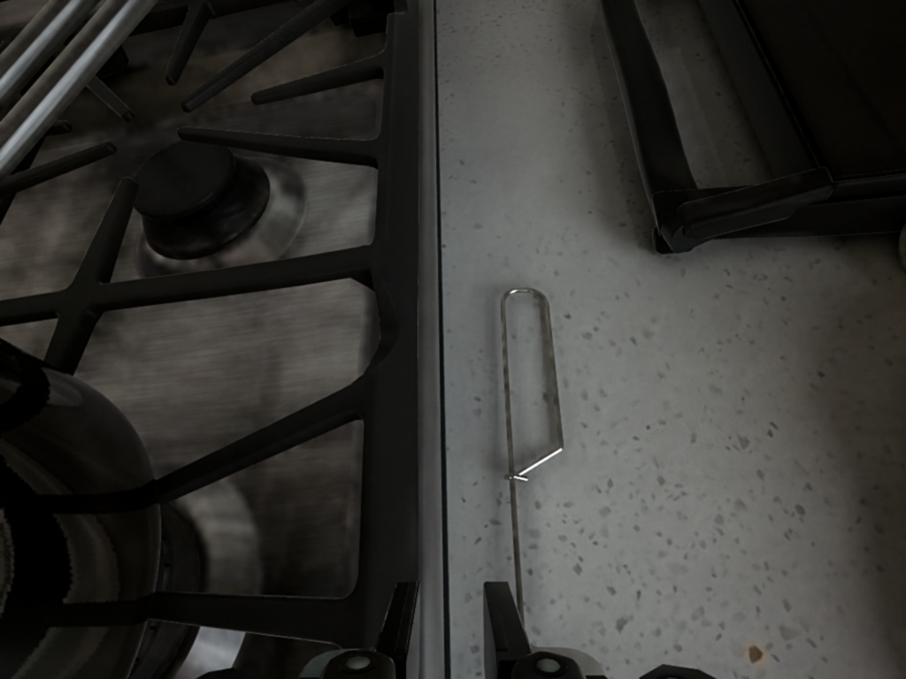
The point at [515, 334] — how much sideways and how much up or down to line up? The sideways and vertical offset from the gripper's axis to the point at [515, 334] is 2.8 cm to the right and 8.1 cm up.
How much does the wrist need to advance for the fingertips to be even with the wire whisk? The wire whisk lies ahead of the gripper tips, along the gripper axis, by 5.0 cm.
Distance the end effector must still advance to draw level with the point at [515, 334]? For the fingertips to be even with the point at [515, 334], the arm must advance 10.1 cm.
